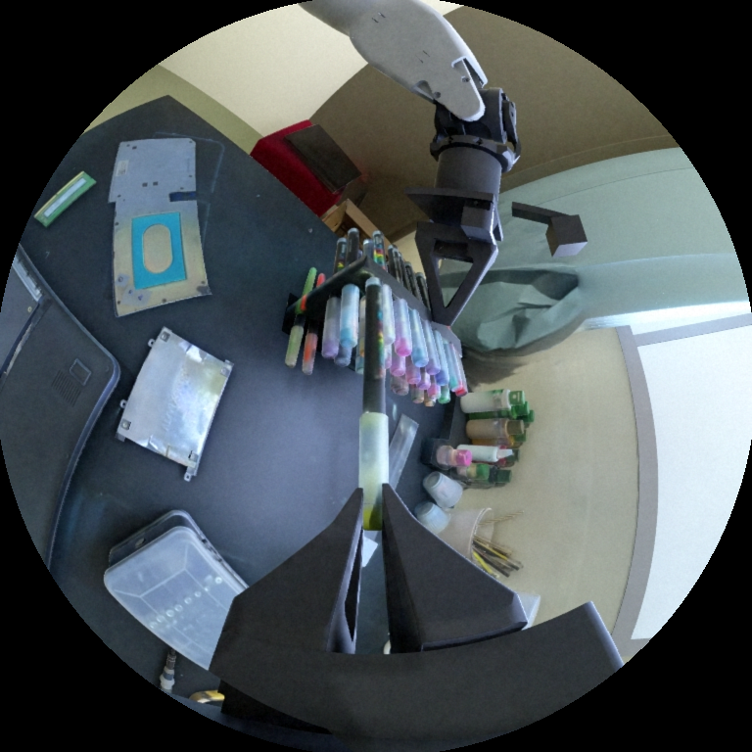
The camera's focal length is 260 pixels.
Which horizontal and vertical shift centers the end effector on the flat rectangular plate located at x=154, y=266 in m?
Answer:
Left 0.193 meters, then up 0.125 meters.
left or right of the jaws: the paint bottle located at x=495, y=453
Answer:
Right.
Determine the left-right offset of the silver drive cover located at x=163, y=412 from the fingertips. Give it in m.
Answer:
Left 0.163 meters.
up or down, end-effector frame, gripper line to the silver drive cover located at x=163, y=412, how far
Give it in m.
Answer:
Up 0.007 meters.
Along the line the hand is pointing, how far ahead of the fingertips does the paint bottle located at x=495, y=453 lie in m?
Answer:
Approx. 0.238 meters.
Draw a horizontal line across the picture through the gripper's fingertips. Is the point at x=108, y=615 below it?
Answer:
Yes.
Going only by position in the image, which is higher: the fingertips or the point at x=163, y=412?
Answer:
The point at x=163, y=412.
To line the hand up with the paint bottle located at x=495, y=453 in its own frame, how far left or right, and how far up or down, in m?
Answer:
Right 0.195 meters, then down 0.151 meters.
